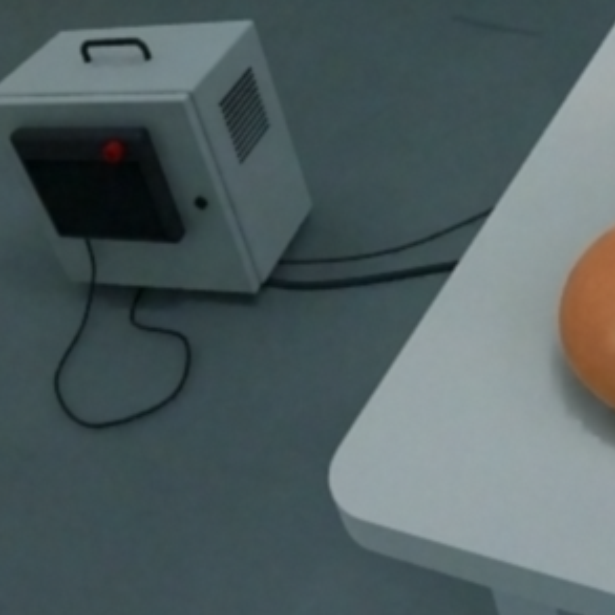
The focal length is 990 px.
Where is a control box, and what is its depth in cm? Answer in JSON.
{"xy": [118, 168], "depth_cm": 164.4}
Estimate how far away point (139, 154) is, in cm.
160.6
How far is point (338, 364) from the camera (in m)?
1.646
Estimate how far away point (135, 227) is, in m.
1.726
